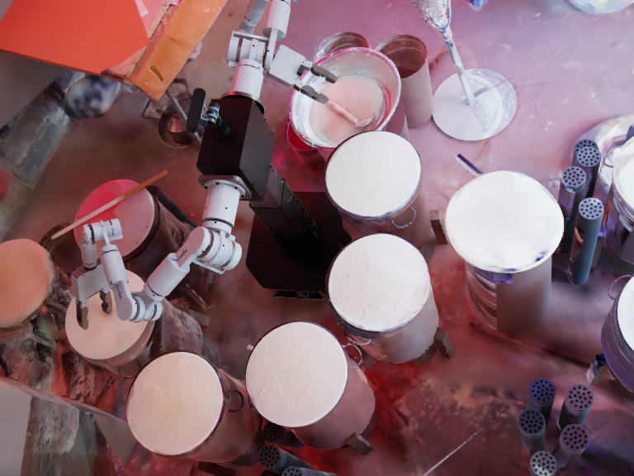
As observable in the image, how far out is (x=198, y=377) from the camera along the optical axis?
274.7 cm

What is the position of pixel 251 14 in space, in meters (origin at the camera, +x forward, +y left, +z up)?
(3.011, 0.276, 0.939)

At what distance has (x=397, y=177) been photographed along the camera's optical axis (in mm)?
2868

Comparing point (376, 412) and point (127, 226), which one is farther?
point (376, 412)

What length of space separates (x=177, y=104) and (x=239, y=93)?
1220 mm

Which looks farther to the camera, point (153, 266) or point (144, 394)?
point (153, 266)

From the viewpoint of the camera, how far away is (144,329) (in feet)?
9.455

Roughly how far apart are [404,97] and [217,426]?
1857 mm

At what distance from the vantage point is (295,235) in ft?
10.654

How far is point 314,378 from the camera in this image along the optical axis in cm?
262.7

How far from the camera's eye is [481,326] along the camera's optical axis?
3367 millimetres

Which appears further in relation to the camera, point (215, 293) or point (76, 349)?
point (215, 293)

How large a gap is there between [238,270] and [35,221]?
53.91 inches

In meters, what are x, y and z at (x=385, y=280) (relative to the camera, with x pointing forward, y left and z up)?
(2.709, -0.261, -0.161)

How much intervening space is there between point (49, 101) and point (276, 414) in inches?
104.83

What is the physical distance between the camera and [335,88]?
3.385m

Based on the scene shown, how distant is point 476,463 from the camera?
3141mm
